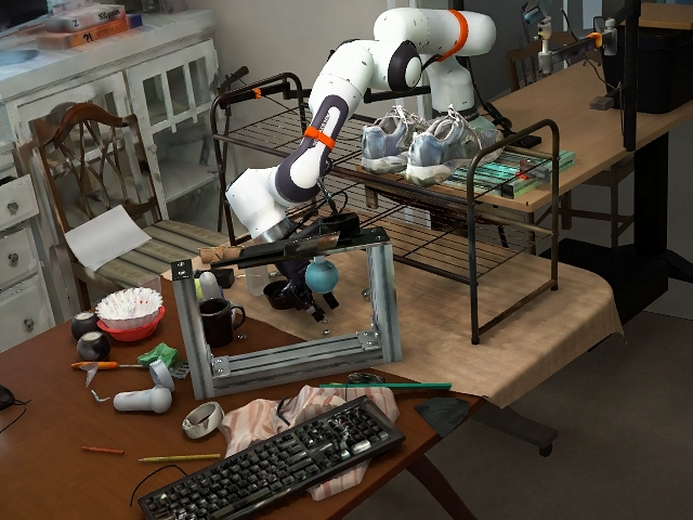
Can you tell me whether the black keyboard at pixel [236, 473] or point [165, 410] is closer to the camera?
the black keyboard at pixel [236, 473]

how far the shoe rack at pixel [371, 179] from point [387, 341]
about 1.1 feet

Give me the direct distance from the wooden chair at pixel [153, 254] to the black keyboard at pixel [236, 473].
about 6.1 feet

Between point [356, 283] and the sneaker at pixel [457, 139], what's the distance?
about 1.6 feet

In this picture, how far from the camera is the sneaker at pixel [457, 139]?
about 6.7 feet

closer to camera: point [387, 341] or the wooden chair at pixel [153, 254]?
point [387, 341]

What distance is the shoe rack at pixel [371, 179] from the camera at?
about 6.9 feet

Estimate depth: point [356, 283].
about 7.8 feet

